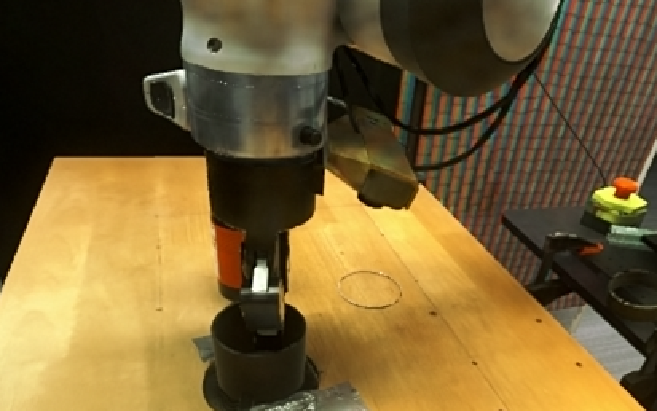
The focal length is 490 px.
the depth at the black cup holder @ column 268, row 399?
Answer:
about 15.9 in
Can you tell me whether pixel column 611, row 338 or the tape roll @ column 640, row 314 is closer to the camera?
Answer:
the tape roll @ column 640, row 314
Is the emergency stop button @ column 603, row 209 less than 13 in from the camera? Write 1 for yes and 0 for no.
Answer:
0
